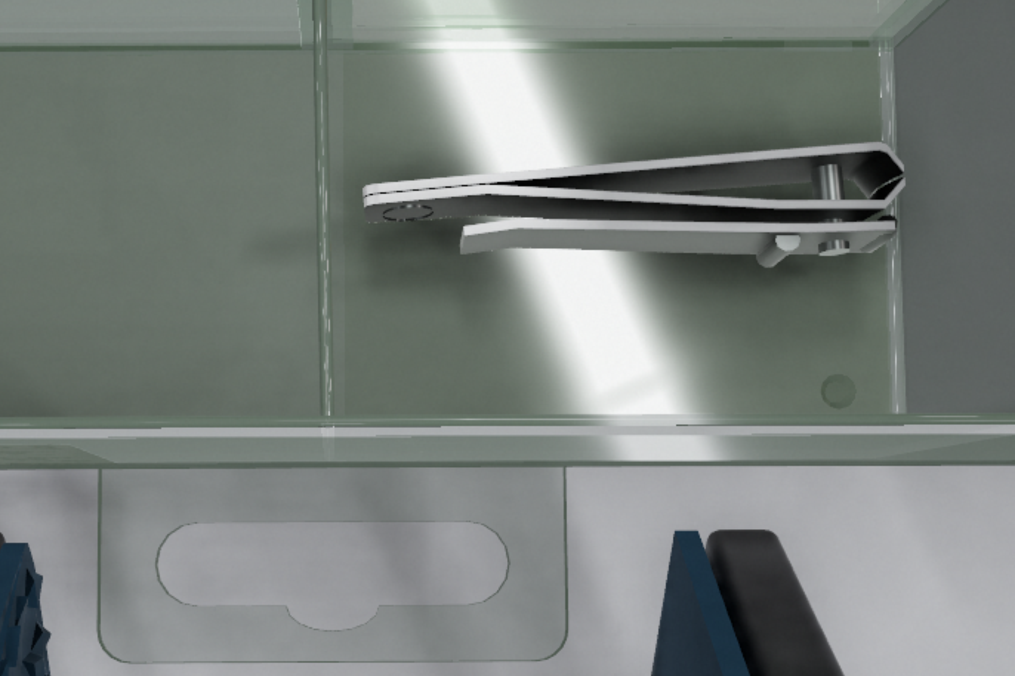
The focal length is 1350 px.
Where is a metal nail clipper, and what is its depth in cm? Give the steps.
Position in the image: (573, 193)
Opposite edges: (461, 234), (895, 198)
Size in pixels = sqrt((895 - 461)**2 + (234 - 198)**2) = 435 px
True size ~ 4.5 cm
Depth = focal length * true size / size in pixels = 1350 * 4.5 / 435 = 14.0 cm
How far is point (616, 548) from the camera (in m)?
0.152
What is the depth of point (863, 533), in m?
0.152
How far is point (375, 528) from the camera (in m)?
0.152
